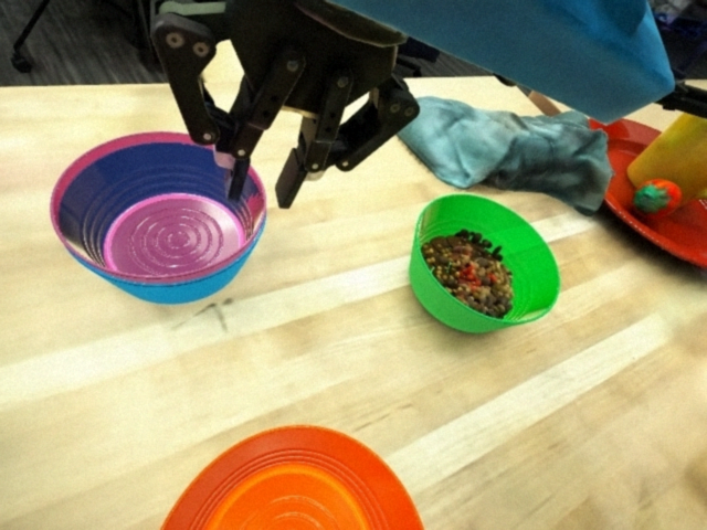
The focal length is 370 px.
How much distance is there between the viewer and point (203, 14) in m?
0.149

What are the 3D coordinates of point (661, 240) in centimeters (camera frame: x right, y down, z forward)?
(32.5, -2.6, 39.0)

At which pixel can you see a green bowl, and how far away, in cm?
[475,216], 32.7 cm

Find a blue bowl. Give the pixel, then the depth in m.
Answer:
(197,288), 0.222 m

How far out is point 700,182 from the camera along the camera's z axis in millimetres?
423

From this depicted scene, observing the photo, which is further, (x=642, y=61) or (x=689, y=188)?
(x=689, y=188)

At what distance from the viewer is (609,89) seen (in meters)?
0.114

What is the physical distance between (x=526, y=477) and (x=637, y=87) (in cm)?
23.8

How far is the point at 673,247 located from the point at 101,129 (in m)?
0.564

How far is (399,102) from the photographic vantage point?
0.200 metres

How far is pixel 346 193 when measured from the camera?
1.143ft

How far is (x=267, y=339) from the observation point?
253mm

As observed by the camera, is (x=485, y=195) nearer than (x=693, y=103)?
No

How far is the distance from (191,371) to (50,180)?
18.9 centimetres

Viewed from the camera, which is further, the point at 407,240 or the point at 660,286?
the point at 660,286

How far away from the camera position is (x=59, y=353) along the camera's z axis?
218 mm

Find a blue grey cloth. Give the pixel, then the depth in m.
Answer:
(444,148), 0.395 m

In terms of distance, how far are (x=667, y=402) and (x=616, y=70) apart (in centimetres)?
32.3

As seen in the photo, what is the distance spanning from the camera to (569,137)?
15.62 inches

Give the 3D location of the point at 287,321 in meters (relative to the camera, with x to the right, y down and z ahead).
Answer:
(-0.047, 0.041, 0.264)

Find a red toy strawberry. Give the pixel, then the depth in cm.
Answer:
(653, 195), 41.0 cm
